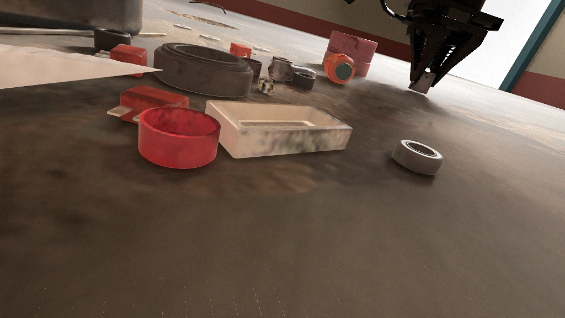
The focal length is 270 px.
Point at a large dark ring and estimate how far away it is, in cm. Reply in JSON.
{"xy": [202, 61], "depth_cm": 14.1}
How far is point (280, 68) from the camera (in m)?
0.218
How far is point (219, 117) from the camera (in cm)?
9.8
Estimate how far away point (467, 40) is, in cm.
35.4
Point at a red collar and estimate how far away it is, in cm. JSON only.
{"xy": [157, 137], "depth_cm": 7.3}
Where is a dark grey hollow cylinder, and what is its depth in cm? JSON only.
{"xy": [303, 81], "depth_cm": 21.8}
